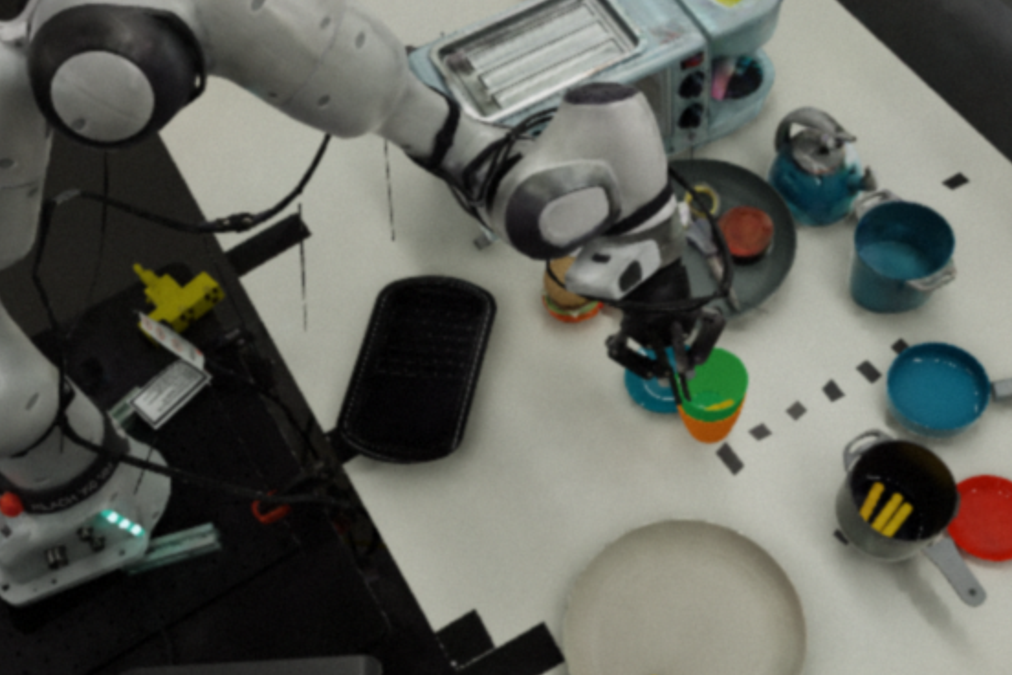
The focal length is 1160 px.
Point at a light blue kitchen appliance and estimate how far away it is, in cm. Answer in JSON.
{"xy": [569, 44], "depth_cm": 138.8}
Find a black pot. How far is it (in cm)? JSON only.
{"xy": [895, 464], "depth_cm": 126.2}
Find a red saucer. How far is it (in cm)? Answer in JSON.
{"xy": [989, 514], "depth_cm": 125.4}
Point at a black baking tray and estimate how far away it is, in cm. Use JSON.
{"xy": [435, 391], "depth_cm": 140.4}
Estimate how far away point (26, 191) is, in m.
0.928
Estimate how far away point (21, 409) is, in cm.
97.1
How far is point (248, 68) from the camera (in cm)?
89.5
